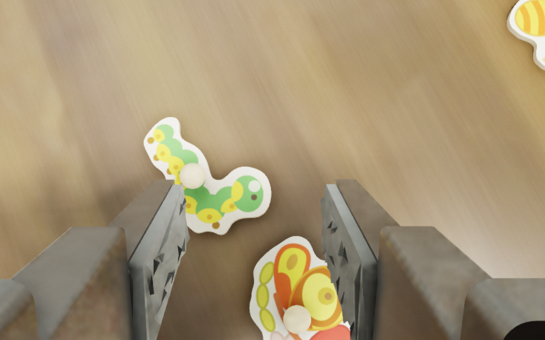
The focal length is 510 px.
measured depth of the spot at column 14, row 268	250 mm
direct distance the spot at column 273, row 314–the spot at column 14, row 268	131 mm
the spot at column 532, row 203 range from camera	251 mm
